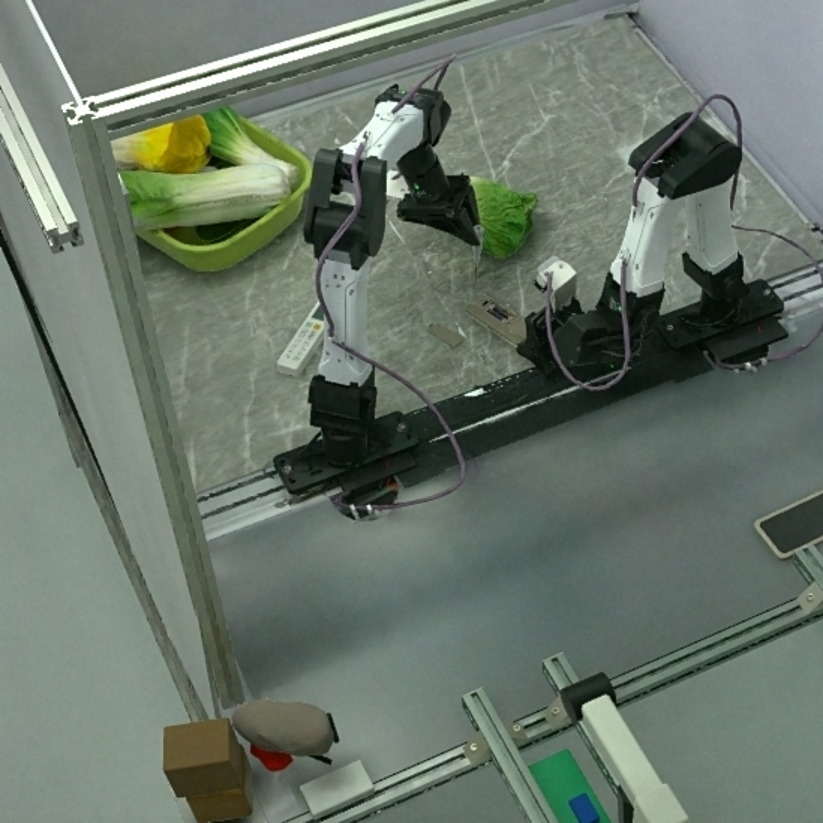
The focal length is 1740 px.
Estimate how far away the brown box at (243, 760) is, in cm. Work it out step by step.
Real span ≈ 20.1 cm
Edges: (169, 782), (337, 733)
Span in the image = √((337 − 169)² + (782 − 733)²) = 175 px
Depth = focal length × real span / span in the image = 1740 × 20.1 / 175 = 199.9 cm
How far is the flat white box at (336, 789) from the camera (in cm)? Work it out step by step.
Real span ≈ 8.3 cm
Edges: (306, 803), (368, 775)
Span in the image = √((368 − 306)² + (803 − 775)²) = 68 px
Depth = focal length × real span / span in the image = 1740 × 8.3 / 68 = 212.4 cm
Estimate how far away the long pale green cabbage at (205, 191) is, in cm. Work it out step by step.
Real span ≈ 8.2 cm
Edges: (204, 172), (207, 224)
Span in the image = √((207 − 204)² + (224 − 172)²) = 52 px
Depth = focal length × real span / span in the image = 1740 × 8.2 / 52 = 274.4 cm
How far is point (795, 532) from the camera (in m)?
2.420
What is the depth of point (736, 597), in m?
2.358
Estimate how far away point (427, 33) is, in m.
1.632
